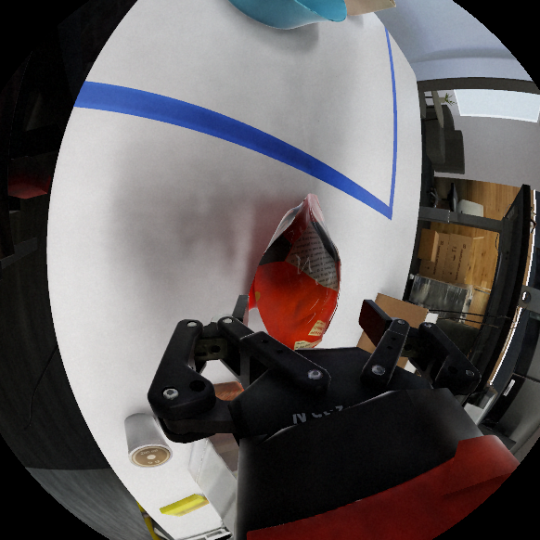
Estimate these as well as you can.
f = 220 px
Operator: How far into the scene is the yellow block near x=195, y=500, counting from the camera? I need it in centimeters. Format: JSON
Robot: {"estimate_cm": 23.7}
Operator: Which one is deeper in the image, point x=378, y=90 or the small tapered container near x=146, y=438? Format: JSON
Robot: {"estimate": "point x=378, y=90"}
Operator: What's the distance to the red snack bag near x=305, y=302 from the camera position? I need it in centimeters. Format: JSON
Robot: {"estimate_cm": 16.8}
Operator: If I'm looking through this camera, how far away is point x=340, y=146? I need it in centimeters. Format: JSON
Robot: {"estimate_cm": 26.2}
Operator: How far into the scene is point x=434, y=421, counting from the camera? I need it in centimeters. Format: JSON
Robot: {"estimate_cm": 2.8}
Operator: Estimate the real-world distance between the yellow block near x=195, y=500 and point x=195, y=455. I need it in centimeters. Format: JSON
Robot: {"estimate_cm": 20.1}
